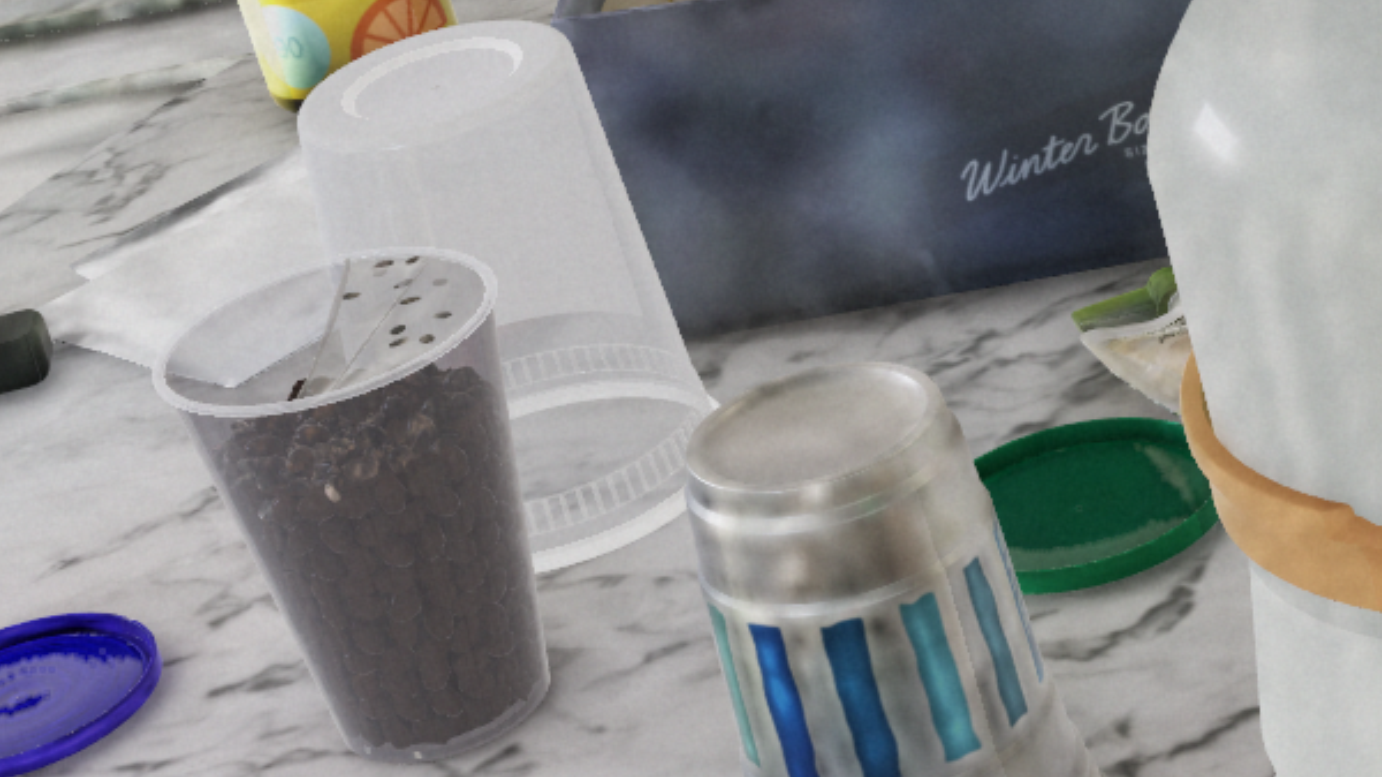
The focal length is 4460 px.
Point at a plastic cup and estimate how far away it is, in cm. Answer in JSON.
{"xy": [399, 625], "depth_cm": 121.9}
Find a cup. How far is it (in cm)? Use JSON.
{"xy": [874, 591], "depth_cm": 105.9}
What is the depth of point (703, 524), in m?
1.077
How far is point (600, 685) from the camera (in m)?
1.253
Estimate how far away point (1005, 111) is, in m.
1.393
